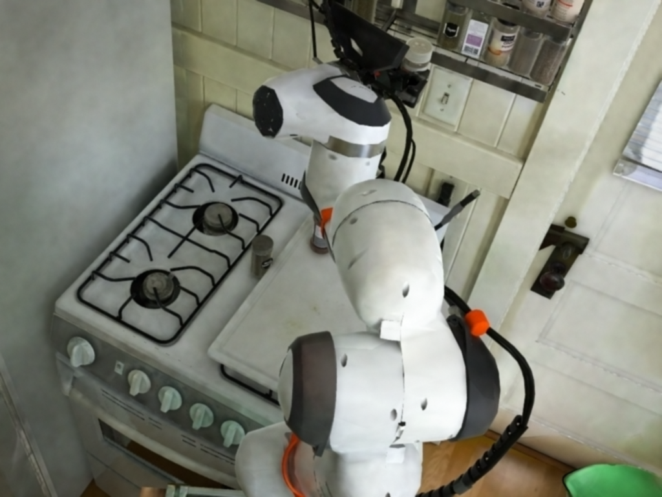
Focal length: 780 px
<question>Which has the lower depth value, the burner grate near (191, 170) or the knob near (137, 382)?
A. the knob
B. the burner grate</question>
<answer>A.</answer>
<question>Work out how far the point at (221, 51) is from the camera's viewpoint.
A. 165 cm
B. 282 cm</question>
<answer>A.</answer>
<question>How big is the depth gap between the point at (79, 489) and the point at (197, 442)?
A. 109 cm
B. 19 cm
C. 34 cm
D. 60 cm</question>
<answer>D.</answer>
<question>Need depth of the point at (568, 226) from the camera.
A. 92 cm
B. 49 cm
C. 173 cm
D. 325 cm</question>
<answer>C.</answer>
